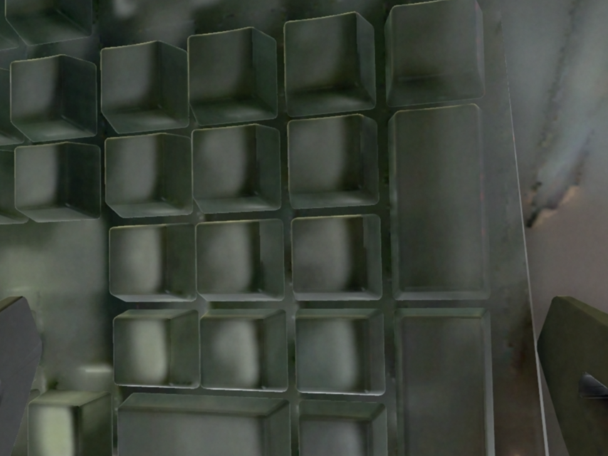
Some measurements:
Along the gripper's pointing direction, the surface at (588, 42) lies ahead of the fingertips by 40 mm.
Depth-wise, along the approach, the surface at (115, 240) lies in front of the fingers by 15 mm.
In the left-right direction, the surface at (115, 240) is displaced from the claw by 37 mm to the left.
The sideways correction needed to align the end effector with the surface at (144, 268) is 30 mm to the left.
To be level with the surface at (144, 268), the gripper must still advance 11 mm.
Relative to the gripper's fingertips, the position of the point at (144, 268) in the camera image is higher.
